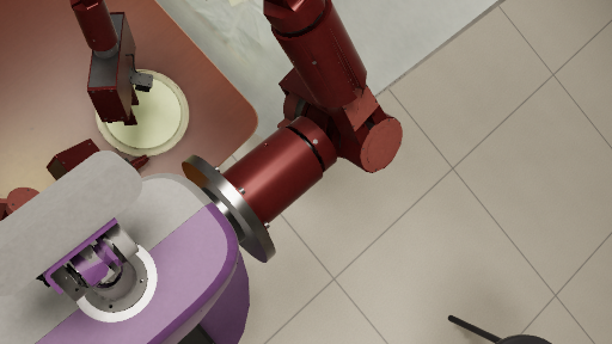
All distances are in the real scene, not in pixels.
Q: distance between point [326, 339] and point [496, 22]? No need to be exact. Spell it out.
One hundred thirty-six centimetres.
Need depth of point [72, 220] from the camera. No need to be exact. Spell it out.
Fifty-three centimetres.
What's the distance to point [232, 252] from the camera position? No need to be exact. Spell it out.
Seventy-two centimetres.
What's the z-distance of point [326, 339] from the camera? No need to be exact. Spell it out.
Two hundred centimetres.
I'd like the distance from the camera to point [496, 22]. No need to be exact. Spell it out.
Two hundred thirty-eight centimetres.
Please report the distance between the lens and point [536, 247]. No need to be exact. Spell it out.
Two hundred twenty-six centimetres.
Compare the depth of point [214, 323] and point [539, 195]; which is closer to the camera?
Point [214, 323].
